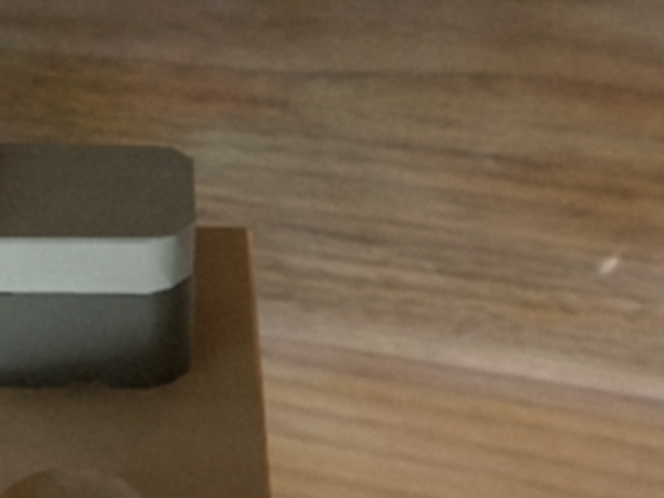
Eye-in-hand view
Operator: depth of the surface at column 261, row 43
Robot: approx. 269 millimeters
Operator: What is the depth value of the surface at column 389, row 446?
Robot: approx. 307 millimeters
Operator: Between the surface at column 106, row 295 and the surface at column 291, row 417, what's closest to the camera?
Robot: the surface at column 106, row 295
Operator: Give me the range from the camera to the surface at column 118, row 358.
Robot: approx. 119 millimeters
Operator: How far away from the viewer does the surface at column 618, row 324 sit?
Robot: approx. 284 millimeters
